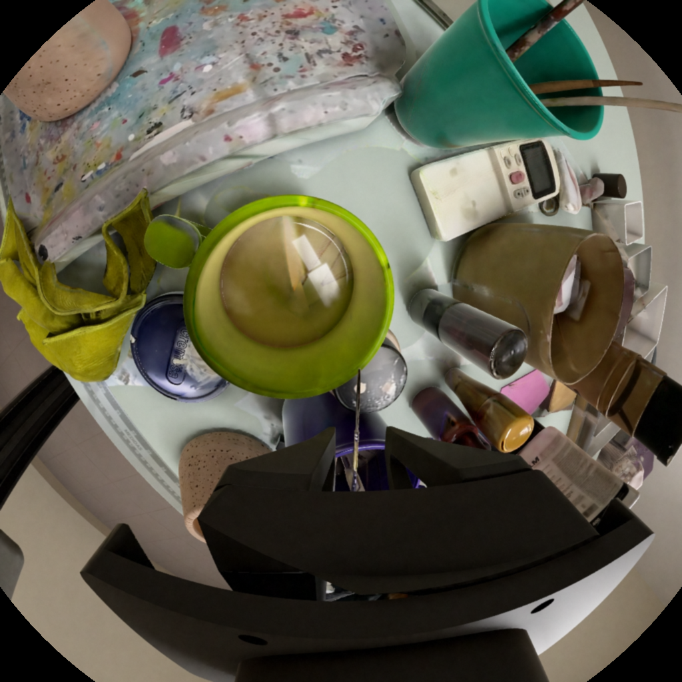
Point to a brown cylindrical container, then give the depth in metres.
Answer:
(489, 266), 0.182 metres

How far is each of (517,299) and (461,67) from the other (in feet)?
0.448

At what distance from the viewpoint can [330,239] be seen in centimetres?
15.2

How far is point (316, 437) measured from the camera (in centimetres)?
9.4

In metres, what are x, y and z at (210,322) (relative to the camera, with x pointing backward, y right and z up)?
(-0.128, -0.062, 0.009)

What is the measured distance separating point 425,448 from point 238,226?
0.330 ft

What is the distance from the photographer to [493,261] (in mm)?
179

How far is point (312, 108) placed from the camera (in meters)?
0.127

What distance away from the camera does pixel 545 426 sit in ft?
1.161

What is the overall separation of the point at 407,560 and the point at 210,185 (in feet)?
0.694

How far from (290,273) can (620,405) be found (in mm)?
290

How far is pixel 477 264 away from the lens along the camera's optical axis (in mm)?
194

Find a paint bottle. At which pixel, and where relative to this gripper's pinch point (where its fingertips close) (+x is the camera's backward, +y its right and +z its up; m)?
(461, 382), offset (-0.109, 0.097, 0.009)

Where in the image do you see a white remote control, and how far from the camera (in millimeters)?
[444,188], 180 millimeters

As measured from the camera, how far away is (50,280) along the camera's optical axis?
0.387 feet

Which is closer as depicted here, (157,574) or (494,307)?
(157,574)

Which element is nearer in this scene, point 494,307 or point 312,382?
point 312,382

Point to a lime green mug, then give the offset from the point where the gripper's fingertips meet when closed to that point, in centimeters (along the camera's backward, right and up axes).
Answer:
(254, 300), offset (-3.0, -5.8, 6.7)

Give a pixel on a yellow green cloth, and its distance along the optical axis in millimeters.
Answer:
(66, 308), 126 millimeters

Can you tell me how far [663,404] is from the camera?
125mm

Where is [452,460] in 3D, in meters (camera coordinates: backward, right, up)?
(-0.059, 0.025, -0.027)

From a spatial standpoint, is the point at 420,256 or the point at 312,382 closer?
the point at 312,382
